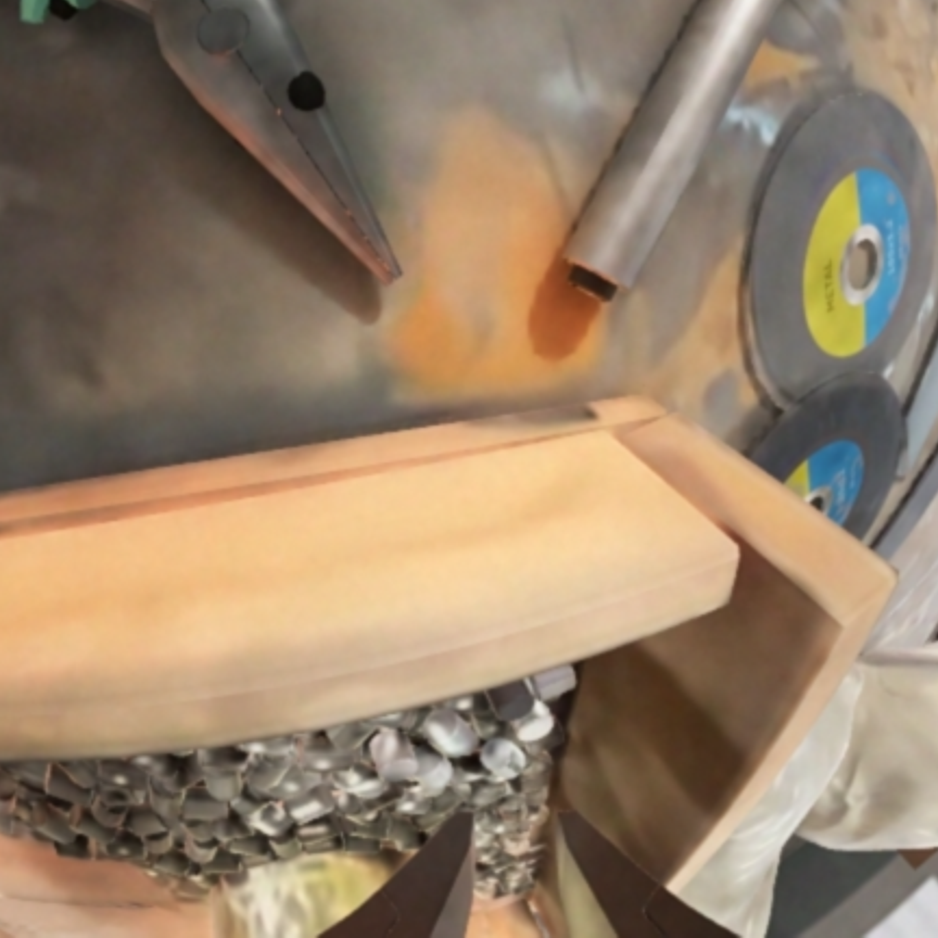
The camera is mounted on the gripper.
Find the offset of the cutting disc near (858, 168) from the fingertip point, expressed in the gripper frame. (in cm) No need to be exact. Return JSON. Count right and down and forward as positive.

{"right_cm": 9, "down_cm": -15, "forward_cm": 4}

Sideways distance, fingertips to the spot at (283, 761), in cm? No need to be exact. Return JSON. Positive means right.

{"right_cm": -6}

Please say if the metal pellet near (450, 743) is on the left or right of the tool. Return JSON.

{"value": "left"}

How should the TCP move, along its own three axes, to reach the spot at (467, 452), in cm? No need to be exact. Return JSON. Positive means right and down and forward.

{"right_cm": -1, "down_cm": -8, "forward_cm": 1}

Using the camera on the wrist, should the hand be nudged up or down to point right at the metal pellet near (450, 743)? Return JSON.

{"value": "up"}

Could you estimate how far the spot at (520, 817) is from the fingertips of the gripper, in cm? No need to be exact. Return JSON.

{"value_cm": 8}

